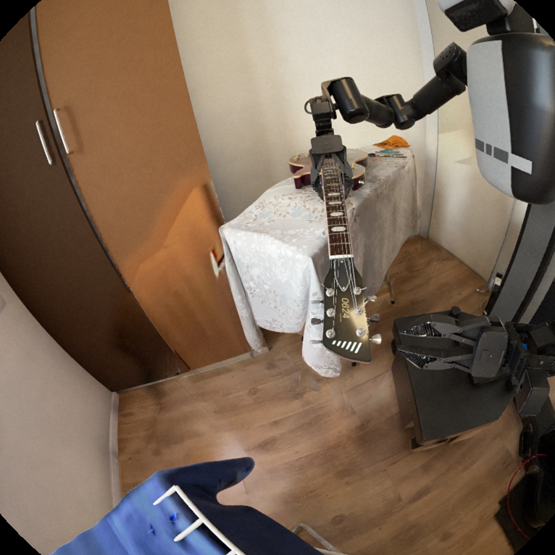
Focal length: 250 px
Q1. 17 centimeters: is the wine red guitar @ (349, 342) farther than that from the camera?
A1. Yes.

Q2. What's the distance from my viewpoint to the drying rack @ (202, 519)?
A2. 21.9 centimeters.

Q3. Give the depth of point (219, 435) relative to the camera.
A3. 100.1 centimeters.

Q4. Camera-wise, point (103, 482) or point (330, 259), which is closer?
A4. Point (330, 259).

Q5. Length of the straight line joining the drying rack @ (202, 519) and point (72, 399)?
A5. 109.5 centimeters.

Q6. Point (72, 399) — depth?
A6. 82.1 centimeters.

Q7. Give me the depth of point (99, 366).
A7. 103.2 centimeters.

